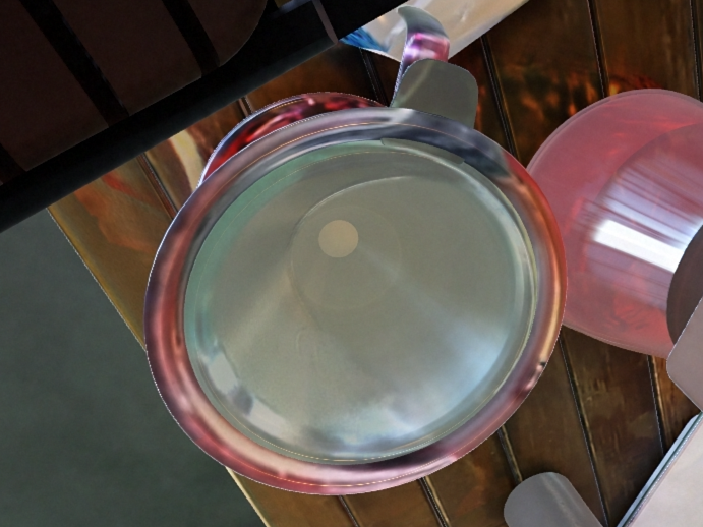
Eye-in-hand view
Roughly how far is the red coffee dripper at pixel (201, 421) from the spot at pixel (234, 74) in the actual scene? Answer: In the real scene, the red coffee dripper at pixel (201, 421) and the spot at pixel (234, 74) are separated by 0.142 metres, point to point.
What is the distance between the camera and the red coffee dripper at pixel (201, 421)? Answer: The camera sees the red coffee dripper at pixel (201, 421) at a depth of 0.151 metres.
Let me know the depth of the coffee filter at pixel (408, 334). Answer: Relative to the camera, the coffee filter at pixel (408, 334) sits at a depth of 0.192 metres.
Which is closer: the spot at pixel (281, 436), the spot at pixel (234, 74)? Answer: The nearer to the camera, of the spot at pixel (281, 436) and the spot at pixel (234, 74), is the spot at pixel (234, 74).
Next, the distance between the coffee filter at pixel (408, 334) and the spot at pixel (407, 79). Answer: A string stretched from the coffee filter at pixel (408, 334) to the spot at pixel (407, 79) would measure 0.095 metres.
